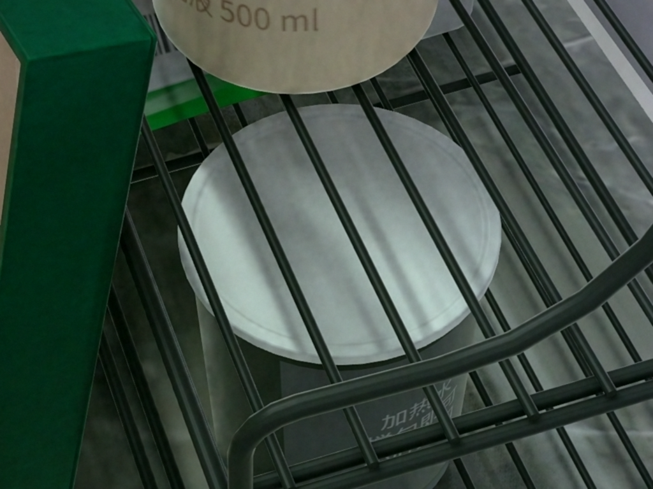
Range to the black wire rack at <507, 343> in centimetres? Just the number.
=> 30.9
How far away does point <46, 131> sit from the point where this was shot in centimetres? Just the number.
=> 31.2
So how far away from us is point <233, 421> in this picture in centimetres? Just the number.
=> 43.7
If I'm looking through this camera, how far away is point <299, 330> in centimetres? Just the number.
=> 38.5
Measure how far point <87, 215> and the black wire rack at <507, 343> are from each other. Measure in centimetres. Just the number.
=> 9.8
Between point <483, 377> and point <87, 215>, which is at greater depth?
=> point <483, 377>
